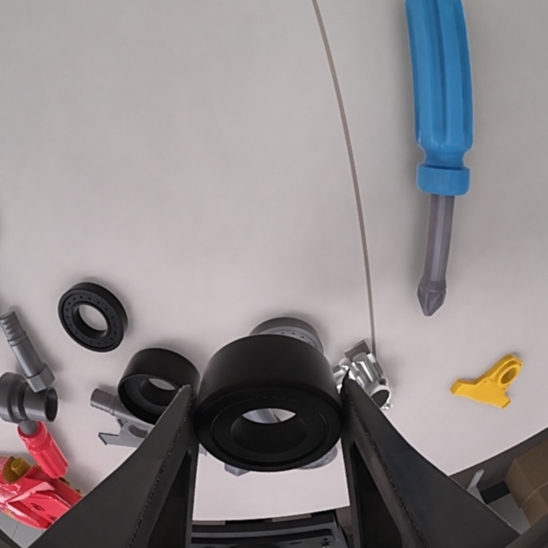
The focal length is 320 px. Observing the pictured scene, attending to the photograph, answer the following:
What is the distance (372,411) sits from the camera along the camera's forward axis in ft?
0.260

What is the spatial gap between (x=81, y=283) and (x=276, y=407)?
125mm

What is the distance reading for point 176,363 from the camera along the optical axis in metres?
0.161

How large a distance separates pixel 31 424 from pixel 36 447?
29 mm

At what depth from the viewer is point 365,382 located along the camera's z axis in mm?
172

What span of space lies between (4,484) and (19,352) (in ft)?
0.741

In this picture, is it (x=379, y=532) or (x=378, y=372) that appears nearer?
(x=379, y=532)

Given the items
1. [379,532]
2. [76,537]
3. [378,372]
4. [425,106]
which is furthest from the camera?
[378,372]

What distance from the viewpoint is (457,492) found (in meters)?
0.047

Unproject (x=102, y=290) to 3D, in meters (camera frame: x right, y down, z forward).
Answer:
(-0.088, 0.010, 0.148)

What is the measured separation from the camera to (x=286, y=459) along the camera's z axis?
9.3cm

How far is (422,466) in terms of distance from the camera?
0.186 feet

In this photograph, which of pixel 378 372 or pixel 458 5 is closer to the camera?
pixel 458 5

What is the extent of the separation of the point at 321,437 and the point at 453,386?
15.6 centimetres

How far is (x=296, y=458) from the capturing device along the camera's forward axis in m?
0.093

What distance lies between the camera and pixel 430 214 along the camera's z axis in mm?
128

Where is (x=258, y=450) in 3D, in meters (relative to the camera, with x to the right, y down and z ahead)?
(-0.005, 0.056, 0.092)
